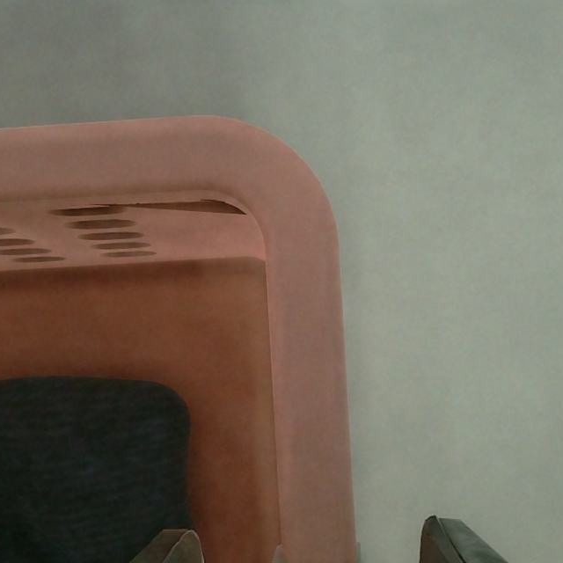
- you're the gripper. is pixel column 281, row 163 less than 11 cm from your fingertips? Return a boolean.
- True
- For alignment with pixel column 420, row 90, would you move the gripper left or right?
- Right.
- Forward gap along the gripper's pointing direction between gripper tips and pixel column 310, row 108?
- 9.6 cm.
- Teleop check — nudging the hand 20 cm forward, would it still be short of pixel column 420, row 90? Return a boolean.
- False
